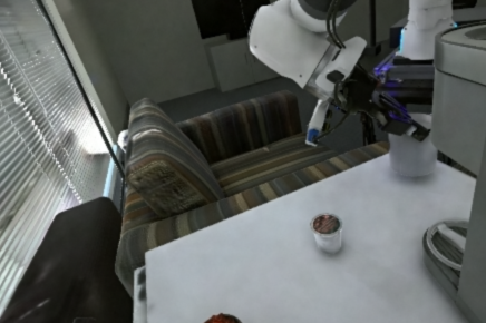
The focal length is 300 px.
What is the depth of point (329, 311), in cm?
38.5
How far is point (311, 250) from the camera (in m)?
0.479
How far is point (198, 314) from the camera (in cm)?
41.3
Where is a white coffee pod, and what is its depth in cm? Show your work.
Position in the image: (324, 229)
Edge pixels: (326, 213), (326, 253)
Size in pixels = 253 - 213 = 40 px
Actual size ≈ 6.2 cm
Distance = focal length × actual size / size in pixels = 300 × 6.2 / 40 = 46.5 cm
